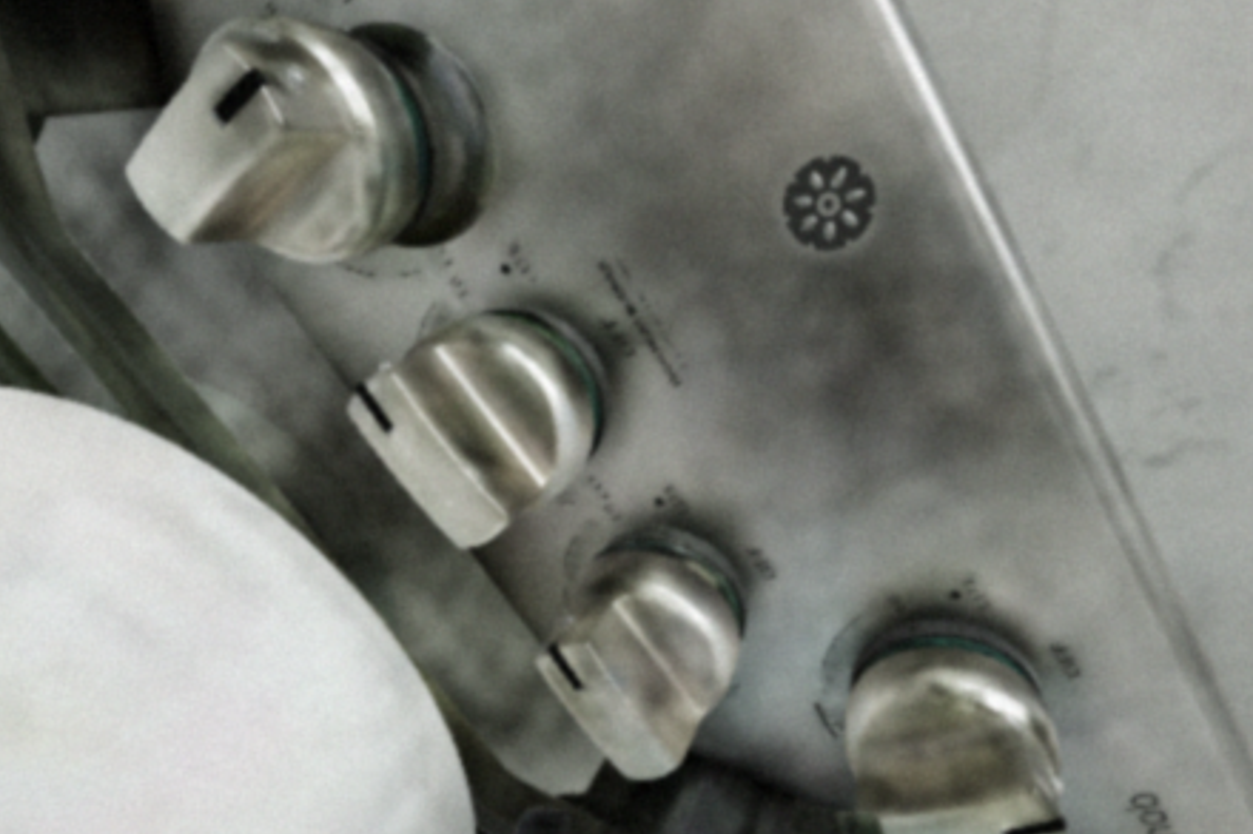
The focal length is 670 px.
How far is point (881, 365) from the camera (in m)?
0.13
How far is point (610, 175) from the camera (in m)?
0.13
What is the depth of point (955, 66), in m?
0.12
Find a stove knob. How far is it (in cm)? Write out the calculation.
Position in the image: (627, 616)
Endpoints: (588, 734), (691, 569)
Size in pixels = sqrt((691 - 588)**2 + (734 - 569)**2) = 195 px
Actual size ~ 4.0 cm
Depth = focal length * actual size / size in pixels = 670 * 4.0 / 195 = 13.7 cm
